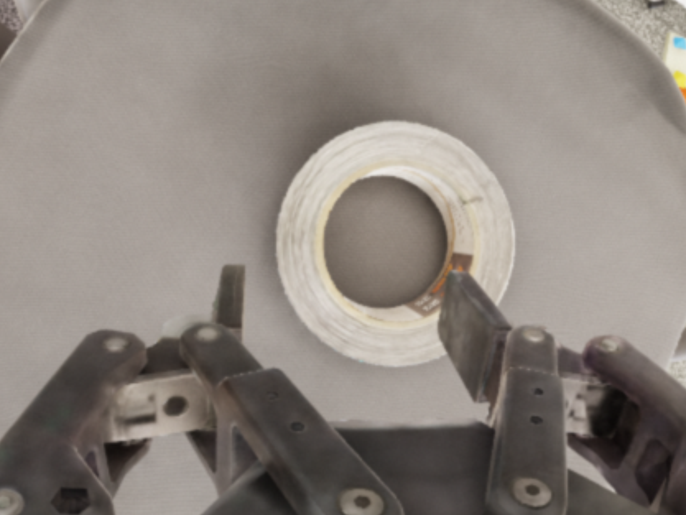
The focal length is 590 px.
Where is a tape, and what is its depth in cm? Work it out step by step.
Pixel: (374, 333)
Edge pixels: (307, 328), (478, 157)
Size in pixels = √((478 - 307)² + (328 - 157)²) = 242 px
Physical size ≈ 12.0 cm
Depth = focal length × physical size / size in pixels = 590 × 12.0 / 242 = 29.3 cm
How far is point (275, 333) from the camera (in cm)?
33.4
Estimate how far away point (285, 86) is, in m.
0.33
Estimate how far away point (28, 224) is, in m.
0.33
